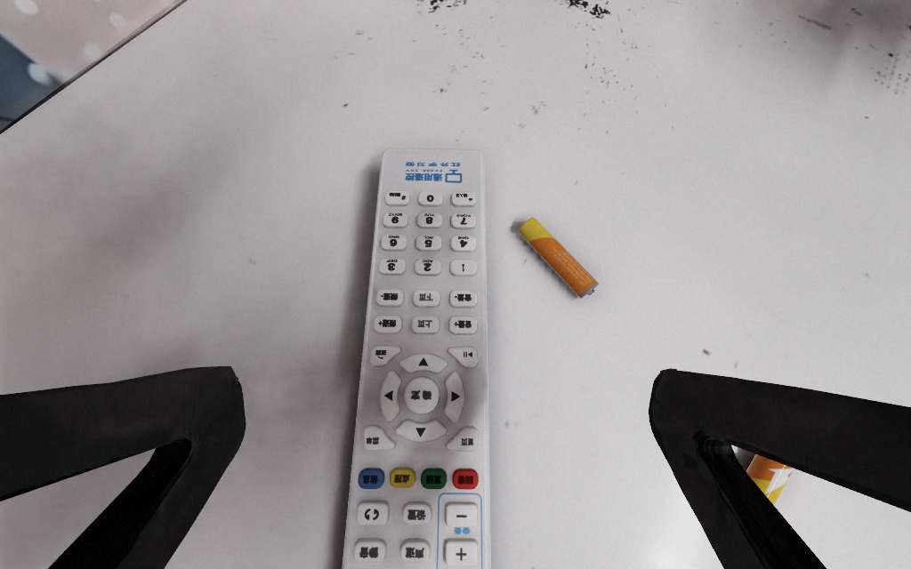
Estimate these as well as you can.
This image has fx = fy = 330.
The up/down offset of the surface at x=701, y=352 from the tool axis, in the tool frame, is 2.1 cm down.
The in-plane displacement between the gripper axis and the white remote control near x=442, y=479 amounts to 0.2 cm left and 4.7 cm down.
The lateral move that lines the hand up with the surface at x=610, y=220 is 8.0 cm right.
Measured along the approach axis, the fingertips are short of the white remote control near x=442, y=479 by 2.8 cm.
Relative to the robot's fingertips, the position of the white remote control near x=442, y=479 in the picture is lower.
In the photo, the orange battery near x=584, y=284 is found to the right of the gripper.
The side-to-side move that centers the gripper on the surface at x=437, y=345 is 0.5 cm left.
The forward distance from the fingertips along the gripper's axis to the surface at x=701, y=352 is 7.0 cm.
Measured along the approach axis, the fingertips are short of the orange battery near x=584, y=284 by 7.6 cm.
